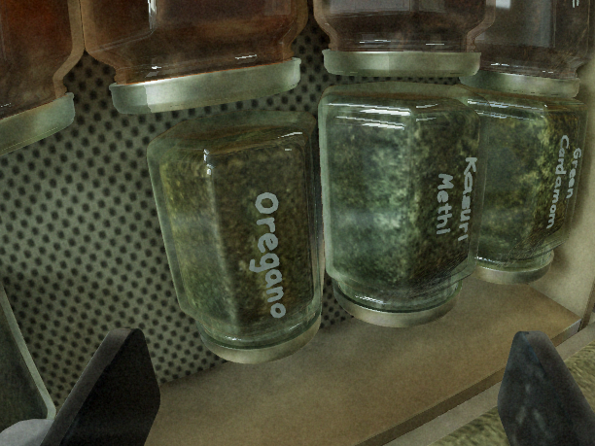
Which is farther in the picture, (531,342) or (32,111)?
(32,111)

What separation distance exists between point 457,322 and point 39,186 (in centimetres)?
22.9

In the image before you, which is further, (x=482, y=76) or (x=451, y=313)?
(x=451, y=313)

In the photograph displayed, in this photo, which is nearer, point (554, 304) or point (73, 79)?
point (73, 79)

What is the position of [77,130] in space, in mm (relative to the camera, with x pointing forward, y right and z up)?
(164, -88, 39)

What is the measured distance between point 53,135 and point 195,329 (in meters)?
0.116

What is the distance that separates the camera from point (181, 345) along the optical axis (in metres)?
0.218

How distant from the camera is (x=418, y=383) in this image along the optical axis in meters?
0.206

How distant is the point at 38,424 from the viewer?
0.063 metres

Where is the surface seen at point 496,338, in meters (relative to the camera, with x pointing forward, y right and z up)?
(0.229, 0.112, -0.064)

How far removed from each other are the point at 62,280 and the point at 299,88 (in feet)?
0.446

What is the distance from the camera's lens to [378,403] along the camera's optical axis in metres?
0.197

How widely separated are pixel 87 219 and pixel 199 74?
96 millimetres

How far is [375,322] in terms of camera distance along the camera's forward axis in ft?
0.632

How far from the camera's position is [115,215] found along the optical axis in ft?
0.599

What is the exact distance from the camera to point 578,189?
0.224 meters

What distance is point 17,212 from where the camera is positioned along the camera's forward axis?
0.163 m
